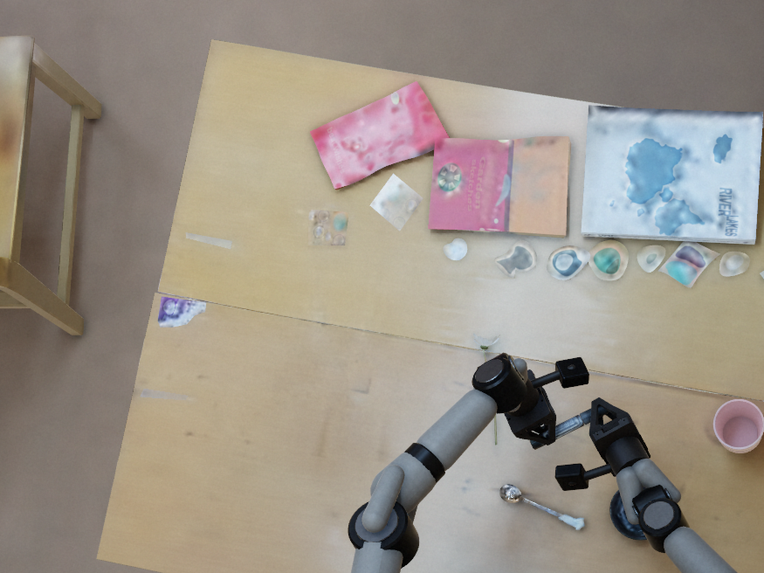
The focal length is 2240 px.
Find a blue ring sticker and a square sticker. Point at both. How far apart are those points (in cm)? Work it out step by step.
Blue ring sticker: pixel (558, 267), depth ≈ 362.0 cm
Square sticker: pixel (698, 257), depth ≈ 357.6 cm
Gap in the image plane ≈ 22.1 cm
Depth gap = 362.0 - 357.6 = 4.4 cm
Straight-line distance = √(gap in the image plane² + depth gap²) = √(22.1² + 4.4²) = 22.5 cm
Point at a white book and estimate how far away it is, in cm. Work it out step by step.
Pixel: (645, 195)
Edges: (585, 170), (759, 178)
Span in the image = √((759 - 585)² + (178 - 170)²) = 174 px
True span ≈ 27.6 cm
Distance from the camera = focal length · true span / span in the image = 2240 · 27.6 / 174 = 355.3 cm
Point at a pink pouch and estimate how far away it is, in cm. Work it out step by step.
Pixel: (370, 147)
Edges: (323, 163), (434, 110)
Span in the image = √((434 - 323)² + (163 - 110)²) = 123 px
True span ≈ 20.5 cm
Distance from the camera = focal length · true span / span in the image = 2240 · 20.5 / 123 = 373.3 cm
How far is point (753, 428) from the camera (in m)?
3.508
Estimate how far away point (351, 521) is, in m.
3.134
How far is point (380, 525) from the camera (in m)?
3.093
